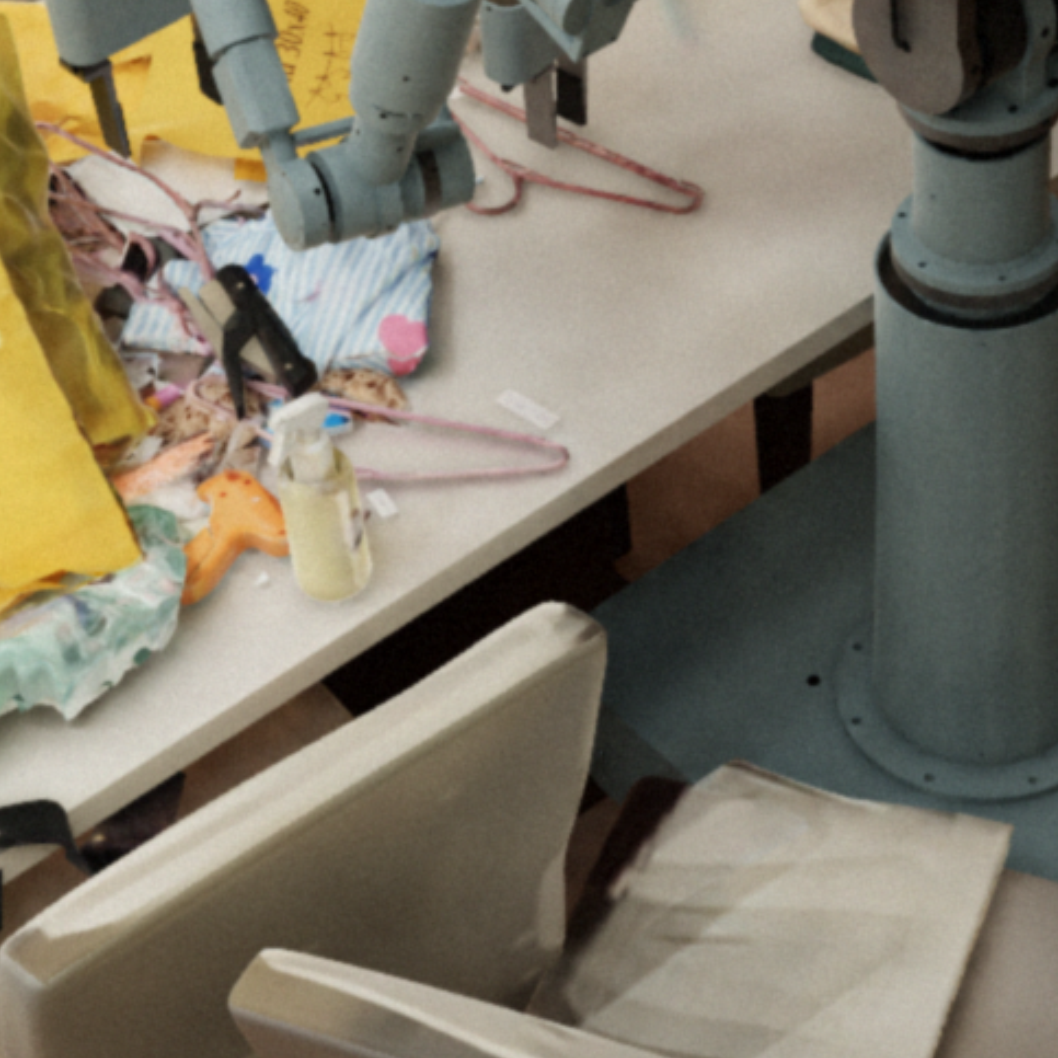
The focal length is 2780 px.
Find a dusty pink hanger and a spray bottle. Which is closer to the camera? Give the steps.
Dusty pink hanger: at (638, 202), depth ≈ 238.3 cm
Spray bottle: at (323, 513), depth ≈ 202.7 cm
Comparison: 202.7 < 238.3
Closer: spray bottle
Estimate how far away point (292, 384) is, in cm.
221.5
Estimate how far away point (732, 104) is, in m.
2.48
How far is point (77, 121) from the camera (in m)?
2.59
